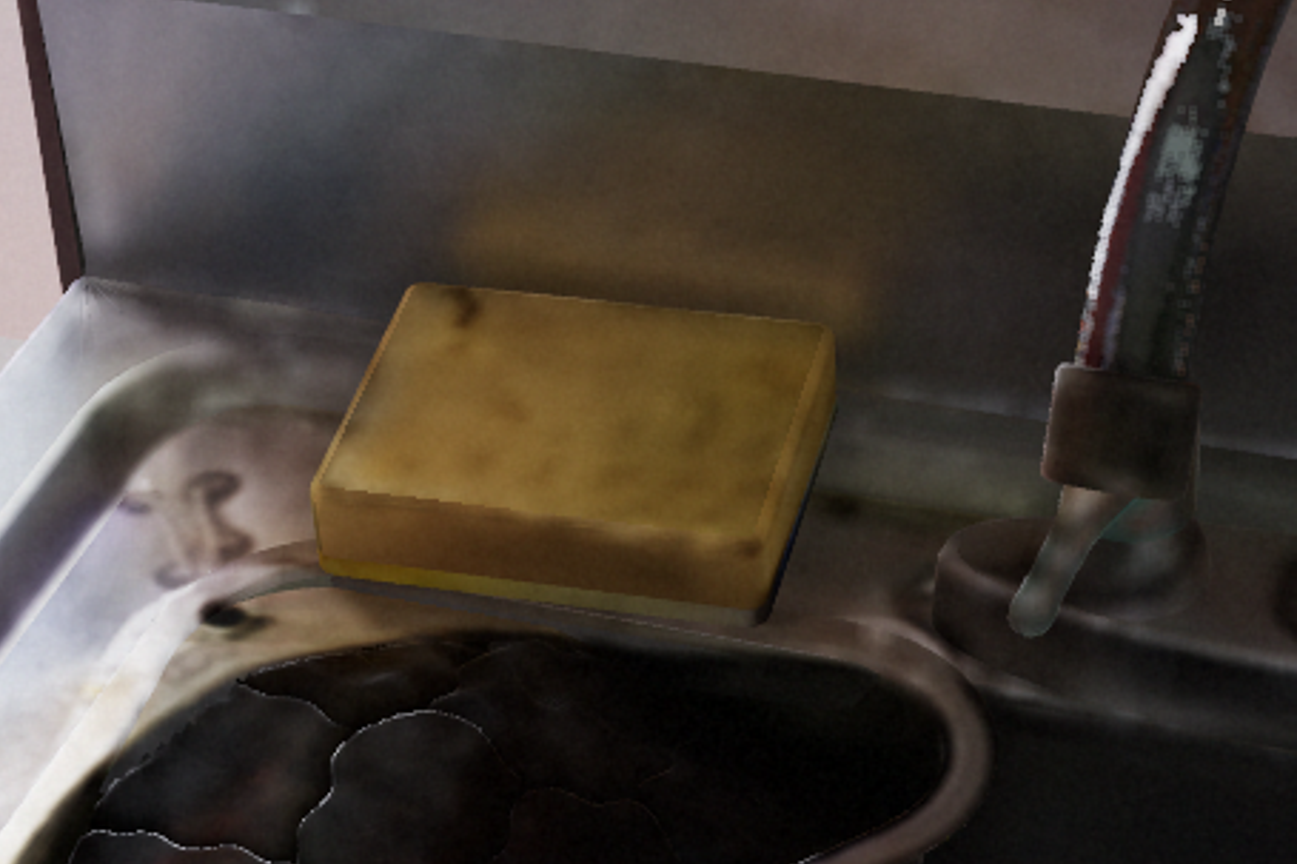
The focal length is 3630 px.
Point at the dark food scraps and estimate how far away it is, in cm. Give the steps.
Pixel: (417, 771)
Edge pixels: (334, 775), (498, 854)
Size in pixels = √((498 - 334)² + (854 - 775)²) = 182 px
True size ≈ 3.8 cm
Distance from the camera = focal length × true size / size in pixels = 3630 × 3.8 / 182 = 75.8 cm
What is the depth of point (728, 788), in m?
0.739
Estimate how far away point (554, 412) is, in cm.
77.7
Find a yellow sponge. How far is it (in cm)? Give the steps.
Pixel: (594, 477)
Edge pixels: (342, 419), (814, 479)
Size in pixels = √((814 - 342)² + (479 - 419)²) = 476 px
True size ≈ 10.2 cm
Distance from the camera = focal length × true size / size in pixels = 3630 × 10.2 / 476 = 77.8 cm
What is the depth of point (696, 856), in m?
0.720
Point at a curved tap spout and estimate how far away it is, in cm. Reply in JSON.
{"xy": [1175, 138], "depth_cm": 53.3}
